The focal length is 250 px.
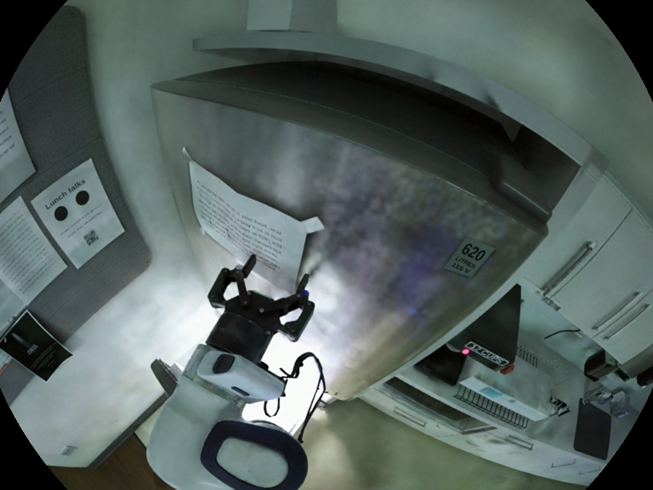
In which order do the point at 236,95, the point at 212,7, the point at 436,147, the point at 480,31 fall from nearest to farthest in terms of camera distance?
1. the point at 436,147
2. the point at 236,95
3. the point at 212,7
4. the point at 480,31

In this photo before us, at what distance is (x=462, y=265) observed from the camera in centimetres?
23.2

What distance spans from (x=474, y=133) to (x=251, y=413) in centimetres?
160.3

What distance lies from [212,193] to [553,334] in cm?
165.9

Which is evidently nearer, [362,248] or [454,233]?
[454,233]

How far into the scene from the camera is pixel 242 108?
24.7 centimetres

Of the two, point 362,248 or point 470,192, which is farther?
point 362,248

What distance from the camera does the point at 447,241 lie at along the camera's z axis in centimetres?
22.3

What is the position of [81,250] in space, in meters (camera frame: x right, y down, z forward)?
(-0.739, 0.016, 0.476)

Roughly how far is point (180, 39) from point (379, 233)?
0.745 m

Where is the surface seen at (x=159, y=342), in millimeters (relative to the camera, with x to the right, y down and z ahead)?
(-859, 504, 993)

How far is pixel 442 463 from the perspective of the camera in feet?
3.744

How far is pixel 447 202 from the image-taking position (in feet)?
0.653

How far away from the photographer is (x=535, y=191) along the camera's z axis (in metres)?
0.188

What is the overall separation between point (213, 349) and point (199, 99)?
13.11 inches

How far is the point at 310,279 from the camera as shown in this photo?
1.252ft

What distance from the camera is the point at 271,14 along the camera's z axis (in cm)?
43.4
